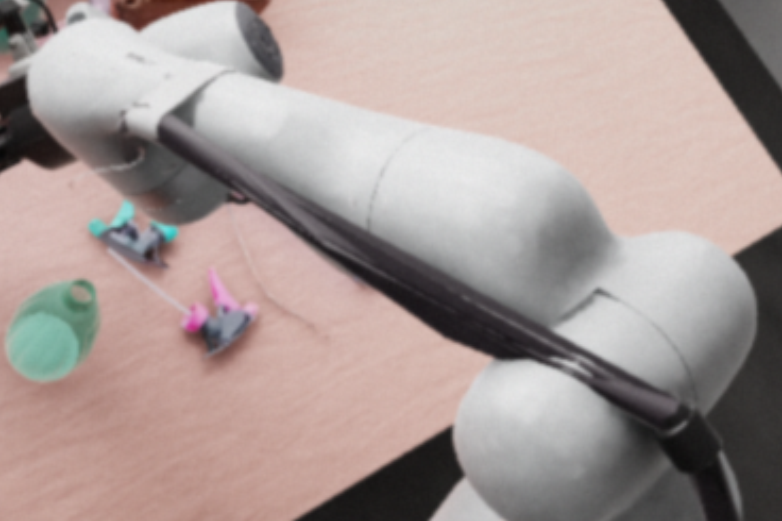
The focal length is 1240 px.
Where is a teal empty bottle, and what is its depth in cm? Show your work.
Location: (69, 326)
Edges: (25, 298), (85, 359)
Apparent span = √((85 - 25)² + (359 - 298)²) = 86 px
Physical span ≈ 8.1 cm
Distance = focal length × physical span / apparent span = 1240 × 8.1 / 86 = 116.8 cm
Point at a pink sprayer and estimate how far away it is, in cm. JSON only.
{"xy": [230, 326], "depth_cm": 133.3}
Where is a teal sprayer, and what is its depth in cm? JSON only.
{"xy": [126, 241], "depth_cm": 132.4}
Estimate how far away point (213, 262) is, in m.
1.39
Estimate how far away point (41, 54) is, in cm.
87.1
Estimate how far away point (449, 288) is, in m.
0.69
